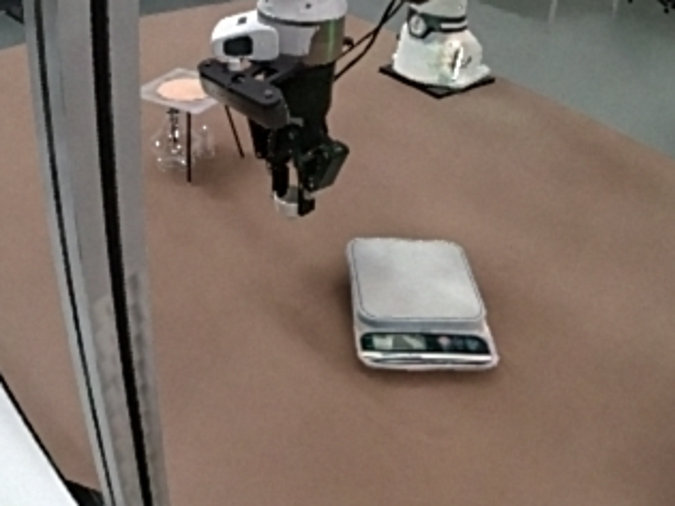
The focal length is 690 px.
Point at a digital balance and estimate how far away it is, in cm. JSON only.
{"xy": [410, 288], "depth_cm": 76.5}
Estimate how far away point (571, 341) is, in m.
0.766
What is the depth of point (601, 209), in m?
1.024
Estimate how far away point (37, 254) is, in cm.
82.3
